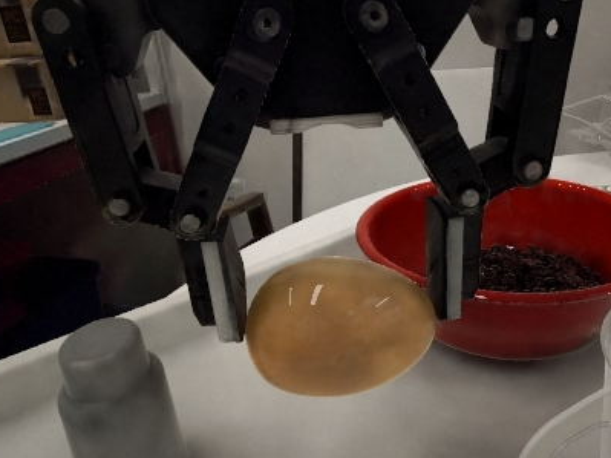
Not the length, the width: how wide is the light brown egg at (x=360, y=350)?
(A) 0.043 m (B) 0.025 m (C) 0.014 m (D) 0.008 m

A

Between the light brown egg at (x=360, y=350) and the grey small bottle, which is at greater depth?
(A) the light brown egg (B) the grey small bottle

B

How much distance lies between the grey small bottle at (x=118, y=449) and the light brown egg at (x=360, y=350), point to point?
(A) 0.102 m (B) 0.177 m

A

Let me know the length of the light brown egg at (x=360, y=350).
(A) 0.041 m (B) 0.061 m

B

